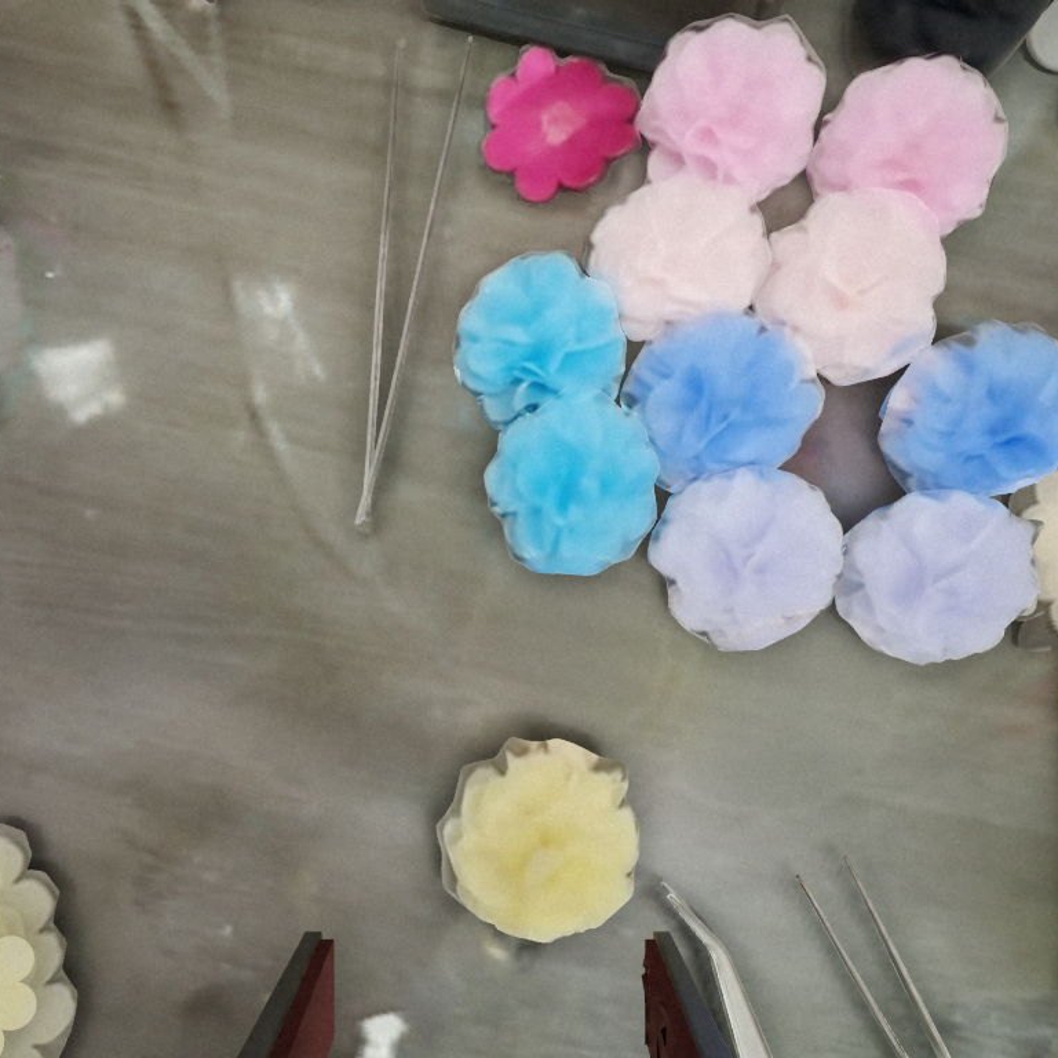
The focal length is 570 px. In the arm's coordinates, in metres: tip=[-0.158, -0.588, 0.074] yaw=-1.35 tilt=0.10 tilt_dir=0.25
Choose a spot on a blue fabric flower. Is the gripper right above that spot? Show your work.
Blue fabric flower: at (601, 489)
Spot straight below the gripper: (489, 915)
Gap right in the image ≈ 0.030 m
Gap up in the image ≈ 0.110 m
Image right, in the arm's axes = (cos(yaw), sin(yaw)) = (cos(-1.35), sin(-1.35)) = (0.219, -0.976)
Image up, in the arm's axes = (-sin(yaw), cos(yaw)) = (0.976, 0.219)
Move = gap right × image right + gap up × image up = 0.030 × (0.219, -0.976) + 0.110 × (0.976, 0.219) = (0.114, -0.005) m
New position = tip + move = (-0.158, -0.588) + (0.114, -0.005) = (-0.044, -0.593) m
Length of the move = √(0.114² + (-0.005)²) = 0.114 m
Lined up (within 0.02 m)? 0.114 ≥ 0.02, so no
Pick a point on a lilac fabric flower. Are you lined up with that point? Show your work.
Lilac fabric flower: at (977, 564)
Spot straight below the gripper: (489, 915)
Gap right in the image ≈ 0.126 m
Gap up in the image ≈ 0.090 m
Image right, in the arm's axes = (cos(yaw), sin(yaw)) = (cos(-1.35), sin(-1.35)) = (0.219, -0.976)
Image up, in the arm's axes = (-sin(yaw), cos(yaw)) = (0.976, 0.219)
Move = gap right × image right + gap up × image up = 0.126 × (0.219, -0.976) + 0.090 × (0.976, 0.219) = (0.115, -0.103) m
New position = tip + move = (-0.158, -0.588) + (0.115, -0.103) = (-0.043, -0.691) m
Length of the move = √(0.115² + (-0.103)²) = 0.154 m
Lined up (within 0.02 m)? 0.154 ≥ 0.02, so no
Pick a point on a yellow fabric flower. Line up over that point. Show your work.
Yellow fabric flower: at (513, 867)
Spot straight below the gripper: (489, 915)
Gap right in the image ≈ 0.006 m
Gap up in the image ≈ 0.014 m
Image right, in the arm's axes = (cos(yaw), sin(yaw)) = (cos(-1.35), sin(-1.35)) = (0.219, -0.976)
Image up, in the arm's axes = (-sin(yaw), cos(yaw)) = (0.976, 0.219)
Move = gap right × image right + gap up × image up = 0.006 × (0.219, -0.976) + 0.014 × (0.976, 0.219) = (0.015, -0.003) m
New position = tip + move = (-0.158, -0.588) + (0.015, -0.003) = (-0.143, -0.591) m
Length of the move = √(0.015² + (-0.003)²) = 0.015 m
Lined up before moving (within 0.02 m)? 0.015 < 0.02, so yes
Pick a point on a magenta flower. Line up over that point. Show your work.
Magenta flower: at (558, 121)
Spot straight below the gripper: (489, 915)
Gap right in the image ≈ 0.021 m
Gap up in the image ≈ 0.224 m
Image right, in the arm's axes = (cos(yaw), sin(yaw)) = (cos(-1.35), sin(-1.35)) = (0.219, -0.976)
Image up, in the arm's axes = (-sin(yaw), cos(yaw)) = (0.976, 0.219)
Move = gap right × image right + gap up × image up = 0.021 × (0.219, -0.976) + 0.224 × (0.976, 0.219) = (0.223, 0.029) m
New position = tip + move = (-0.158, -0.588) + (0.223, 0.029) = (0.065, -0.559) m
Length of the move = √(0.223² + 0.029²) = 0.225 m
Lined up before moving (within 0.02 m)? 0.225 ≥ 0.02, so no
